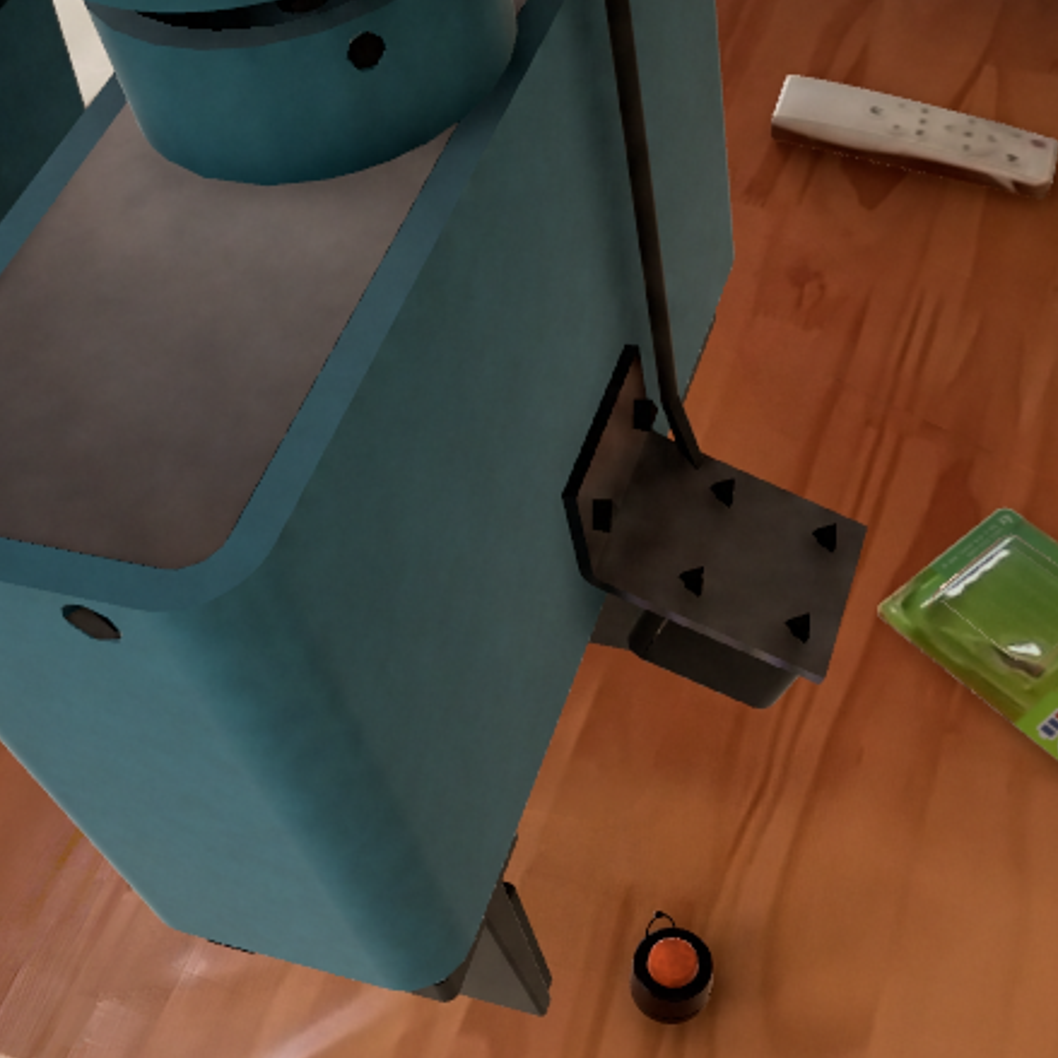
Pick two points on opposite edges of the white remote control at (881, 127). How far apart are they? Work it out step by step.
True size: about 14.3 cm
Endpoints: (776, 104), (1055, 167)
Size in the image = sqrt((1055 - 776)^2 + (167 - 104)^2) = 286 px
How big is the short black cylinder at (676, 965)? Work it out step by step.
True size: about 3.1 cm
Endpoints: (650, 1018), (693, 933)
Size in the image = sqrt((693 - 650)^2 + (1018 - 933)^2) = 95 px
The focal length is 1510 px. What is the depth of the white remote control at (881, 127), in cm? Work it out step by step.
Depth = focal length * true size / size in the image = 1510 * 14.3 / 286 = 75.5 cm
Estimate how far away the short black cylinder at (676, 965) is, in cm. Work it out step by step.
Depth = focal length * true size / size in the image = 1510 * 3.1 / 95 = 49.3 cm
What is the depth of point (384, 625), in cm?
14.7
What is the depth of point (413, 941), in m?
0.18
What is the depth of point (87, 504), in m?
0.13
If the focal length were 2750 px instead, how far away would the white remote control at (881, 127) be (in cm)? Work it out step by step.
Depth = focal length * true size / size in the image = 2750 * 14.3 / 286 = 137.5 cm
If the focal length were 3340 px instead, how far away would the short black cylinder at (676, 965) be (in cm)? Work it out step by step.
Depth = focal length * true size / size in the image = 3340 * 3.1 / 95 = 109.0 cm
